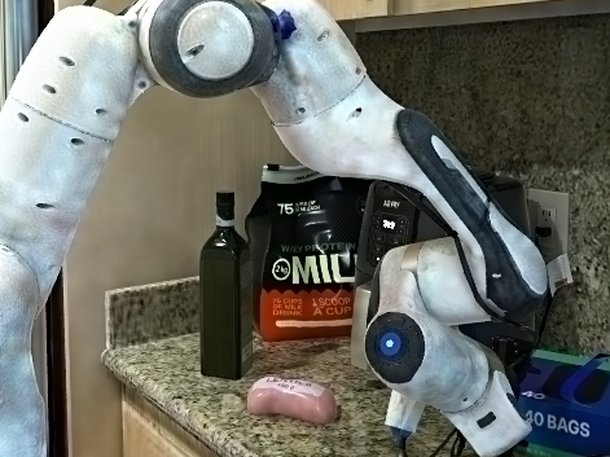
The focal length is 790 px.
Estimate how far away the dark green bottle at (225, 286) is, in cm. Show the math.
Actual span ≈ 28.9 cm
Endpoints: (225, 203), (225, 378)
Apparent span = 378 - 203 = 175 px
Depth = focal length * actual span / apparent span = 790 * 28.9 / 175 = 130.5 cm
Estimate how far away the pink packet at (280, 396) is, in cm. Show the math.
Actual span ≈ 12.9 cm
Endpoints: (248, 392), (336, 405)
Apparent span = sqrt((336 - 248)^2 + (405 - 392)^2) = 89 px
Depth = focal length * actual span / apparent span = 790 * 12.9 / 89 = 114.5 cm
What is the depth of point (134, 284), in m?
1.478
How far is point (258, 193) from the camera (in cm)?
160.4
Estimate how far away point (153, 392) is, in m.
1.274
